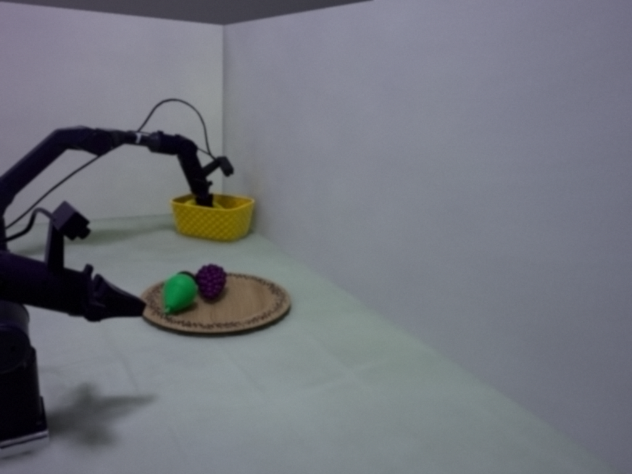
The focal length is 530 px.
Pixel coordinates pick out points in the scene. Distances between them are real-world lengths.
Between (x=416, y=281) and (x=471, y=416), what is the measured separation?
28.8 centimetres

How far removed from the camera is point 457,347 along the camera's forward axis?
925mm

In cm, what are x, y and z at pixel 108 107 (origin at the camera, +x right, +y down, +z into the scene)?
(-63.6, -39.8, 162.1)

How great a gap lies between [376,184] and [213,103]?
907 mm

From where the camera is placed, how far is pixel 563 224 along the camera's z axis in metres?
0.722

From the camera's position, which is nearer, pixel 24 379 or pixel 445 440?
pixel 24 379

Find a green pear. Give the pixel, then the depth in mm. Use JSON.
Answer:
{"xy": [182, 291], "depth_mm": 1041}

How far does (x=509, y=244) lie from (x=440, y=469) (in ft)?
1.121

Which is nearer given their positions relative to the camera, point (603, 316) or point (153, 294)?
point (603, 316)

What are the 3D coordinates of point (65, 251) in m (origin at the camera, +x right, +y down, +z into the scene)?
(-0.654, 0.038, 1.383)

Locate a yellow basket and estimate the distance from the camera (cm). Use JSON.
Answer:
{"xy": [208, 222], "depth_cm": 150.8}

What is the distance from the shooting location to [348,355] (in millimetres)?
938

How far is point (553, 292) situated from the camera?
74.6cm

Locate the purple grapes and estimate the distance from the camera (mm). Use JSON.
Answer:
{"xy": [213, 281], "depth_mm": 1114}

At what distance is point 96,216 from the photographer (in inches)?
66.59

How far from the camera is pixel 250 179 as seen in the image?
64.87 inches

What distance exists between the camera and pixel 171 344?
3.089 ft

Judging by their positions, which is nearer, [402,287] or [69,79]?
[402,287]

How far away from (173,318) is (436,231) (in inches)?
20.35

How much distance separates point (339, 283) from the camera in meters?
1.248
